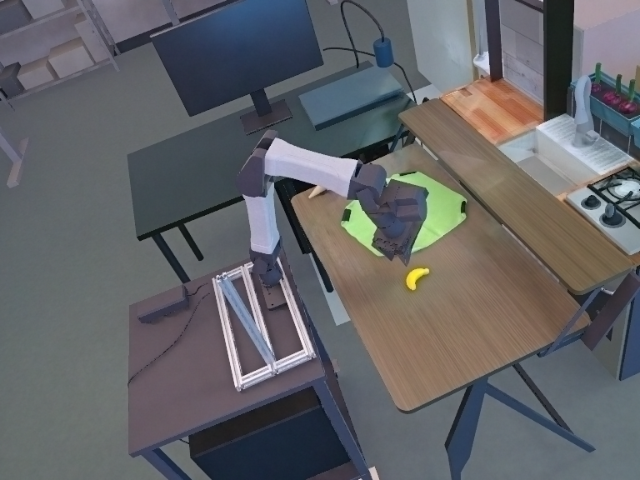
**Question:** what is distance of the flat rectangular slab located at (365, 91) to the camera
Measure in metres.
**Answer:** 2.1

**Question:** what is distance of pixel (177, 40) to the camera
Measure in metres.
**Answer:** 1.9

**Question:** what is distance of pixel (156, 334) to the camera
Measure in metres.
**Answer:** 1.4

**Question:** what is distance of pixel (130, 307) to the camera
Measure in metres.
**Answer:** 1.5

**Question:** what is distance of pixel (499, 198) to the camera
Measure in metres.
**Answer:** 1.2

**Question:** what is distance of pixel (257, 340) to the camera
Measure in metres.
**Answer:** 1.2

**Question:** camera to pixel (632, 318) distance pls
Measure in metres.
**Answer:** 1.5

